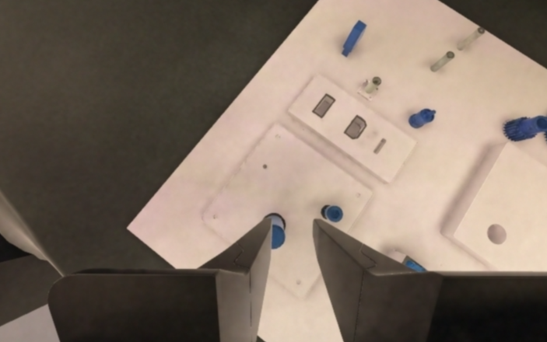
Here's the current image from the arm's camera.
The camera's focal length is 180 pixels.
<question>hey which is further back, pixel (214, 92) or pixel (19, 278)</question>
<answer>pixel (19, 278)</answer>
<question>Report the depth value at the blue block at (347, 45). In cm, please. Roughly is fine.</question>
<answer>17</answer>
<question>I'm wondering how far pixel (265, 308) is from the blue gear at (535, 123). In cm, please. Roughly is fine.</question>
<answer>29</answer>
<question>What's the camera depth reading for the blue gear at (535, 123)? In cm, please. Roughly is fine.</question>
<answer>15</answer>
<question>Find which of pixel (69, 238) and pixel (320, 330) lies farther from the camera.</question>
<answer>pixel (69, 238)</answer>
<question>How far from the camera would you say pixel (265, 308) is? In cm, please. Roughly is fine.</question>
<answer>16</answer>
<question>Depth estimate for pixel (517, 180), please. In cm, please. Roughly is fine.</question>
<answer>15</answer>
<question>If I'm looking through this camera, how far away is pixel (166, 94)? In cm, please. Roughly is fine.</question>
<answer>19</answer>
